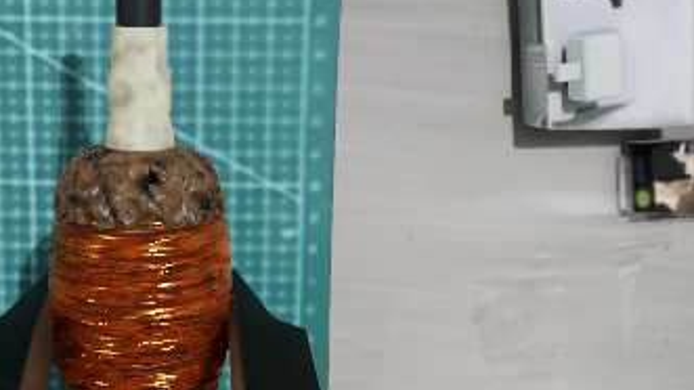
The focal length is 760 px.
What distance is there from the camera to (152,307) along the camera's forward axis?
136 millimetres

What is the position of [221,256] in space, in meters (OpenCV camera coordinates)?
(-0.025, 0.012, 0.148)

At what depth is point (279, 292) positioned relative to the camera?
0.778 feet

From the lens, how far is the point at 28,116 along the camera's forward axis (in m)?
0.209

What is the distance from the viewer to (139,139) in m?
0.140

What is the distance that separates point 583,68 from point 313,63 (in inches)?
12.73

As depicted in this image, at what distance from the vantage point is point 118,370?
0.452 ft

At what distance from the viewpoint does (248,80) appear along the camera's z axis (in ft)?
0.733

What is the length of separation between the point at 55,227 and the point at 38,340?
0.076 feet

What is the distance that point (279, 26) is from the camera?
22.3cm

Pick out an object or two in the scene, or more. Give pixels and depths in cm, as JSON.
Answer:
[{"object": "copper-wrapped spindle", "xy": [107, 242], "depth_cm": 13.4}]

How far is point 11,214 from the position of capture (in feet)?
0.698

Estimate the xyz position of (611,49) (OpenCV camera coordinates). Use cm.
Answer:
(15.2, -8.8, 51.2)
